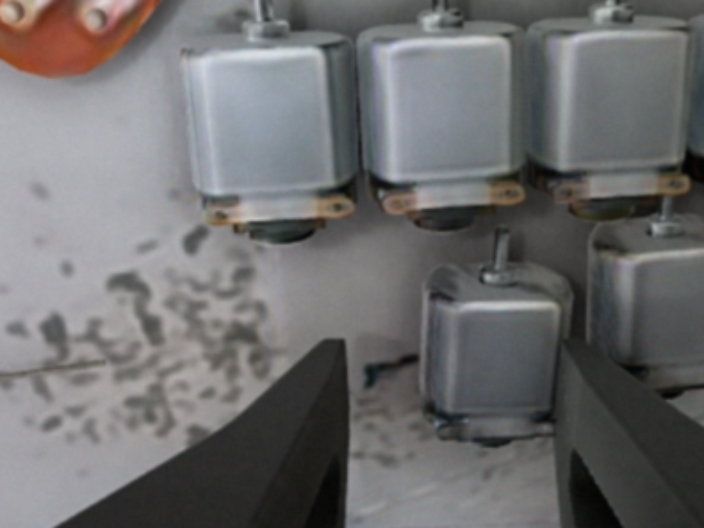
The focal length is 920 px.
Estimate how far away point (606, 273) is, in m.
0.116
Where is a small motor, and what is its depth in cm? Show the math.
Location: (492, 350)
Endpoints: (491, 449), (501, 224)
Size in pixels = sqrt((501 - 491)^2 + (449 - 224)^2) = 225 px
Physical size: about 3.0 cm
Depth = focal length * physical size / size in pixels = 920 * 3.0 / 225 = 12.3 cm
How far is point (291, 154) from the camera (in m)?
0.100
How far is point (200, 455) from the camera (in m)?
0.076
